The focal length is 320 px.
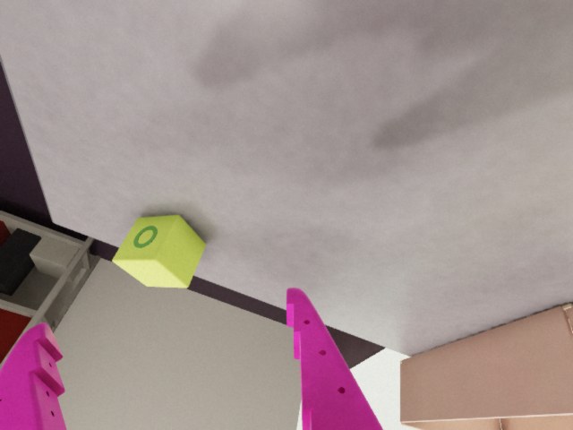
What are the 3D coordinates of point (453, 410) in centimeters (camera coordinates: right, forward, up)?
(11.2, 21.5, -13.1)

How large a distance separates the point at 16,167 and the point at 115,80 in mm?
1912

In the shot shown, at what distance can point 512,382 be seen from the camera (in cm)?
18.1

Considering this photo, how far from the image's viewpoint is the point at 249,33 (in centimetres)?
9.3

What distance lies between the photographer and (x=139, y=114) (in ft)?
0.412

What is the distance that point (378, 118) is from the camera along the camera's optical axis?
4.17 inches

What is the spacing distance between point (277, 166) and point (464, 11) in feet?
0.254

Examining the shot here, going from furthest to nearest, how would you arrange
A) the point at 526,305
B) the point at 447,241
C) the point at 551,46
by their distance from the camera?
the point at 526,305
the point at 447,241
the point at 551,46

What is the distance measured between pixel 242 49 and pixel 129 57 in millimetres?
40

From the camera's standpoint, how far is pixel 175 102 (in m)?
0.118

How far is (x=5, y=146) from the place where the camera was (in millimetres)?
1434

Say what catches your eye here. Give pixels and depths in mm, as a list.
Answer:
- green cube (160, 262): 161 mm

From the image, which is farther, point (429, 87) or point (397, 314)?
point (397, 314)

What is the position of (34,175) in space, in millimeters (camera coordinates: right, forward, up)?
(-1234, 1573, 195)

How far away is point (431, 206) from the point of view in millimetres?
133

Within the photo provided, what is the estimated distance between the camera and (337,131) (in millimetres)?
113

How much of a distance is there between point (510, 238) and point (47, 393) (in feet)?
0.560
